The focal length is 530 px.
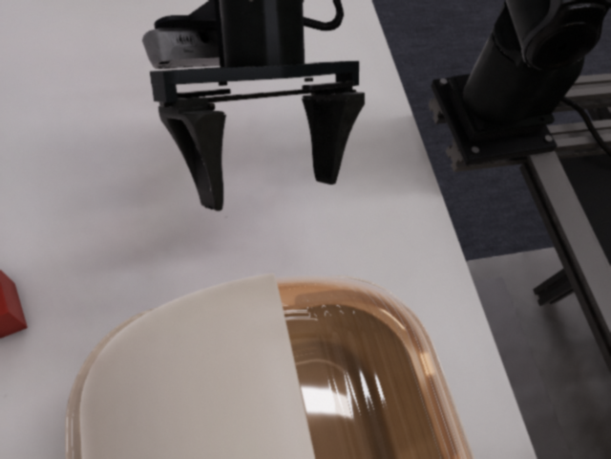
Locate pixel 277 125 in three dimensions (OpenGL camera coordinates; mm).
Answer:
(-34, 125, -637)

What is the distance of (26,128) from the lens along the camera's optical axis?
59.3cm

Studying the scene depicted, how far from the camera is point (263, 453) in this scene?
234mm

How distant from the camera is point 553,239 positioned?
57.9 centimetres

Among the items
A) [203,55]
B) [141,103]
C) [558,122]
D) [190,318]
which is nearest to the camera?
[190,318]

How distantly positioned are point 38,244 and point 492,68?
0.48 m

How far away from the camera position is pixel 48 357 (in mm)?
488

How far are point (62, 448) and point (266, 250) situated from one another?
0.853 feet

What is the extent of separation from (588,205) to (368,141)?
0.852ft

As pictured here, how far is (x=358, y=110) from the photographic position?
0.41 metres

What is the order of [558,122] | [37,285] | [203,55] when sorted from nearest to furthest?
1. [203,55]
2. [37,285]
3. [558,122]

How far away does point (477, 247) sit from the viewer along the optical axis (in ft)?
4.80

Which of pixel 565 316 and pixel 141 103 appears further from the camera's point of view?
pixel 565 316

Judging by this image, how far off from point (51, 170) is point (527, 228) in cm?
131.0

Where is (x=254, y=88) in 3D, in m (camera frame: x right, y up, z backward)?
(-0.064, 0.176, -0.658)

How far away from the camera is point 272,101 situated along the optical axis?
2.140 feet

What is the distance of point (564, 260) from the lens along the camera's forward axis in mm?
565

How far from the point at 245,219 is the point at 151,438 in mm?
344

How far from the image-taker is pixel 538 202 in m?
0.59

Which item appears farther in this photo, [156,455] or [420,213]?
[420,213]

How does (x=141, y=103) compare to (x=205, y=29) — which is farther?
(x=141, y=103)

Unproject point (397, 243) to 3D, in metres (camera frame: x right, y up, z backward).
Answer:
(0.102, -0.015, -0.585)

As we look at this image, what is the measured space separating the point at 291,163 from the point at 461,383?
300 millimetres
